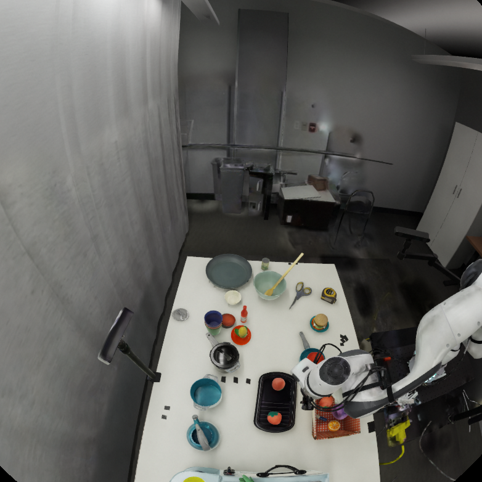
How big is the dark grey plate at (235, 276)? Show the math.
Real size ≈ 25.7 cm
Opposite edges: (205, 271), (252, 271)
Size in pixels = 252 − 205 = 47 px
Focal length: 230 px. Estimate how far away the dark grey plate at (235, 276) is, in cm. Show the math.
Distance = focal length × real size / size in pixels = 230 × 25.7 / 47 = 125.8 cm
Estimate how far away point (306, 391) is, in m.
0.489
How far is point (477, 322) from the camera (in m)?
0.244
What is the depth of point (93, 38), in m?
0.556
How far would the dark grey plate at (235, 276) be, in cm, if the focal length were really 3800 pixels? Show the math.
Distance = focal length × real size / size in pixels = 3800 × 25.7 / 47 = 2077.9 cm
